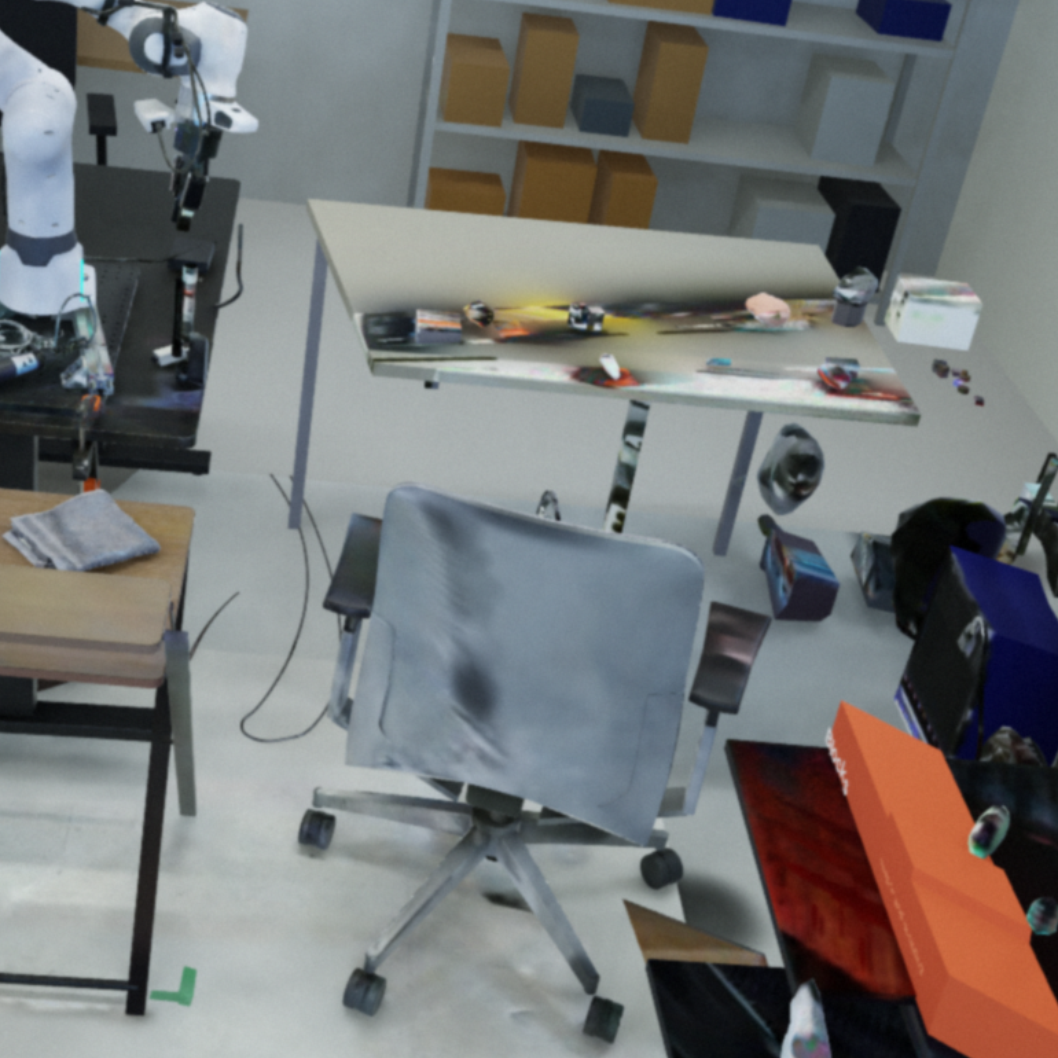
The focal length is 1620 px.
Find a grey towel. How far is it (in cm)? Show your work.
Pixel: (111, 535)
Opposite edges: (16, 548), (133, 519)
Span in the image = √((133 − 16)² + (548 − 519)²) = 121 px
Real span ≈ 18.0 cm
Depth = focal length × real span ÷ span in the image = 1620 × 18.0 ÷ 121 = 241.0 cm
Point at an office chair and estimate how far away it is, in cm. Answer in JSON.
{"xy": [507, 689], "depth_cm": 239.8}
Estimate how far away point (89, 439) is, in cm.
262.5
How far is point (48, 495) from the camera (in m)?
2.568
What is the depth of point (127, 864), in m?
2.877
